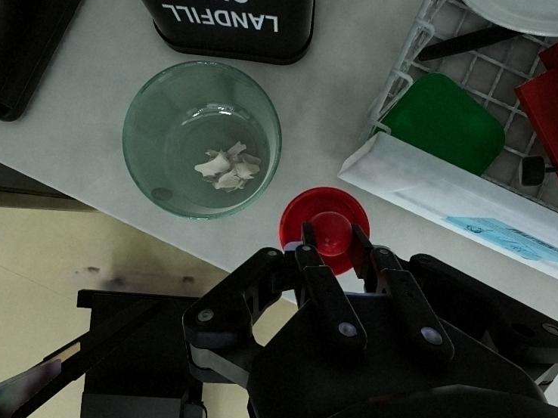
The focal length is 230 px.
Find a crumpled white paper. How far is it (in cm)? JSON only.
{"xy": [224, 175], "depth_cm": 22.4}
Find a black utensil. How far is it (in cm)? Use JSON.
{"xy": [434, 50], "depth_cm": 27.5}
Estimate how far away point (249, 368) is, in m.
0.072
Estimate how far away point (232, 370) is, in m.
0.075
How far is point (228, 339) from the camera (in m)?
0.076
